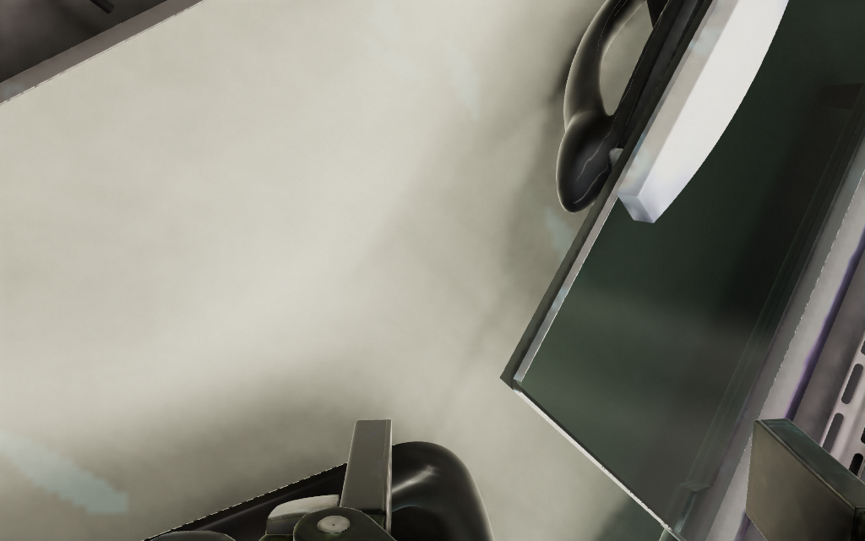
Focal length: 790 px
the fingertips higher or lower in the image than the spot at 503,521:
higher
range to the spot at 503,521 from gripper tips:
12.1 centimetres
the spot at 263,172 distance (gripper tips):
9.3 centimetres
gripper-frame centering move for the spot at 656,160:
3.3 centimetres right, then 5.6 centimetres up
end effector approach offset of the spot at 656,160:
5.3 centimetres
